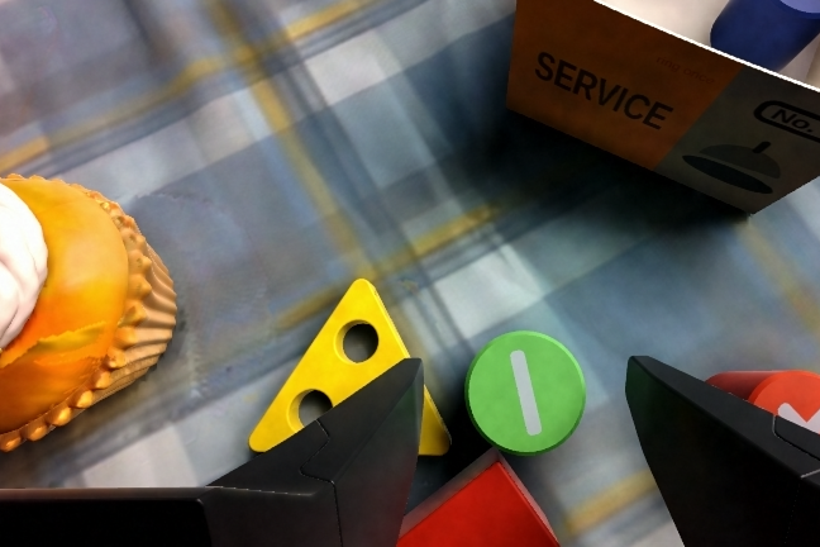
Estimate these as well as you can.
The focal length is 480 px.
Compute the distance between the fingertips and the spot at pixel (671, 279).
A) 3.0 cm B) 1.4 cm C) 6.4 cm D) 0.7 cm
C)
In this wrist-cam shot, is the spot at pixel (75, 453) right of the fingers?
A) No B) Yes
A)
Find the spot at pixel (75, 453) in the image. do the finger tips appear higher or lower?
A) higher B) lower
A)
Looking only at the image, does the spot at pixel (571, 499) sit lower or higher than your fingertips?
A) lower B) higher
A)
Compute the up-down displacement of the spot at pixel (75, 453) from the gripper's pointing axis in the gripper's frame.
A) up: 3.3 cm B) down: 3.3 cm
B)
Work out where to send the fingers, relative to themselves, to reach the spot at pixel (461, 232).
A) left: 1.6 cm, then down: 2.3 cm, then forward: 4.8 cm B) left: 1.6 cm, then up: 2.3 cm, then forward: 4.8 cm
B)
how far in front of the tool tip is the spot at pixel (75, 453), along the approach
1.5 cm.
